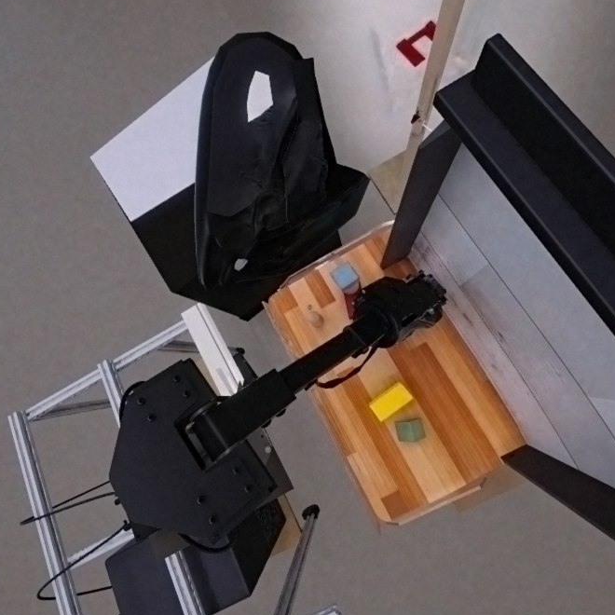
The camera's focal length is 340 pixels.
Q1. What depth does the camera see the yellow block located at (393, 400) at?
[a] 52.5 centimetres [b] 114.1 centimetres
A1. [a]

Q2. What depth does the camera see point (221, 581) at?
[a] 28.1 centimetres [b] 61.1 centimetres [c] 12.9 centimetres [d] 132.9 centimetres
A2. [b]

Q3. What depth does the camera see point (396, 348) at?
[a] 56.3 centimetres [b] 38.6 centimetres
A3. [a]

